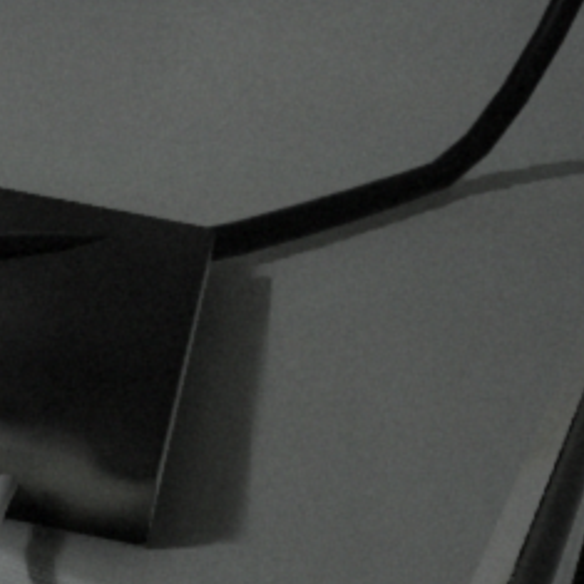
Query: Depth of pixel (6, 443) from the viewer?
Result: 0.23 m.
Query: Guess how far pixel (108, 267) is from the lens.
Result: 0.29 m.
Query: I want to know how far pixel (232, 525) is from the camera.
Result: 0.24 m.
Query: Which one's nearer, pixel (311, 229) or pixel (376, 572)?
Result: Pixel (376, 572).
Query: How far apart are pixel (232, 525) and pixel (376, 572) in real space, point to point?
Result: 0.02 m.
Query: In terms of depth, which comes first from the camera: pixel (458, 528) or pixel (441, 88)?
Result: Pixel (458, 528).
